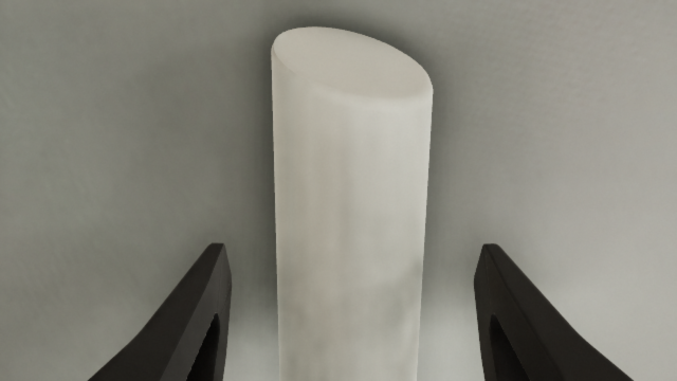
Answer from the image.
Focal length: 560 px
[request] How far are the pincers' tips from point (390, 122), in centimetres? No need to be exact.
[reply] 4 centimeters
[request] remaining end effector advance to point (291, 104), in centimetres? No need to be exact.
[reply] 1 centimeter
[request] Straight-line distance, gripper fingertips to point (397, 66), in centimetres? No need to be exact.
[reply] 4 centimeters
